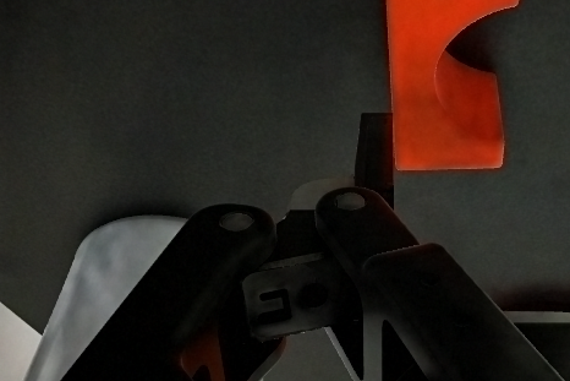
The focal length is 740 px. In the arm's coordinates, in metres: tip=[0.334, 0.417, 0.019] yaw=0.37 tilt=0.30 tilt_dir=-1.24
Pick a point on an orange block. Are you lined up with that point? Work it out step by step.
Orange block: pixel (436, 102)
Going straight down, the gripper lands at: (495, 20)
Error right in the picture: about -0.016 m
Error up in the picture: about -0.003 m
Picture right, in the arm's axes = (cos(yaw), sin(yaw)) = (cos(0.37), sin(0.37)) = (0.932, 0.362)
Picture up, in the arm's axes = (-sin(yaw), cos(yaw)) = (-0.362, 0.932)
Move = error right * picture right + error up * picture up = -0.016 * (0.932, 0.362) + (-0.003) * (-0.362, 0.932) = (-0.014, -0.009) m
Target = tip + move = (0.334, 0.417) + (-0.014, -0.009) = (0.320, 0.408) m
Length of the move = sqrt((-0.014)^2 + (-0.009)^2) = 0.017 m
Lined up (within 0.02 m)? 0.017 < 0.02, so yes
